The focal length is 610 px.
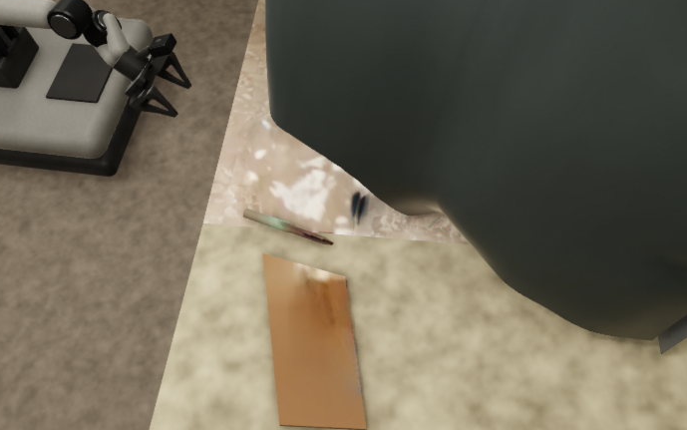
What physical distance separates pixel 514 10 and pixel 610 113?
0.110 metres

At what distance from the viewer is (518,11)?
1.536ft

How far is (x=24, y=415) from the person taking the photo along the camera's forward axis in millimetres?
1460

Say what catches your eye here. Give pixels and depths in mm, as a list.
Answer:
- brown rectangular board (315, 338): 702 mm

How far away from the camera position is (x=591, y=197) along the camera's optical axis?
1.646 feet

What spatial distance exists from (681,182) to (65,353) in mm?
1489

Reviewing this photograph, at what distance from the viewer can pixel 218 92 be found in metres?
1.906

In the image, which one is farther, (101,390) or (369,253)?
(101,390)

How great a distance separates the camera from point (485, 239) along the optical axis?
2.121ft

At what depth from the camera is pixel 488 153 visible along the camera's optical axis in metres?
0.565

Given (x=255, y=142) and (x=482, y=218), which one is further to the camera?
(x=255, y=142)

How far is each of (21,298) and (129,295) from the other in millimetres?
287

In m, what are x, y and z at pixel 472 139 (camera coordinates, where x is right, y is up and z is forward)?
(0.123, 0.073, 0.580)

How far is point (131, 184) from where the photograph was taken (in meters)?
1.760

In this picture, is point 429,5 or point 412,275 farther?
point 412,275

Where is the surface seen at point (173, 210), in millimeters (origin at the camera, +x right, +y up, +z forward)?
(-475, 14, 1709)

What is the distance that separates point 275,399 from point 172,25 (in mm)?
1694

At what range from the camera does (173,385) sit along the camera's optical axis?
69.5 centimetres
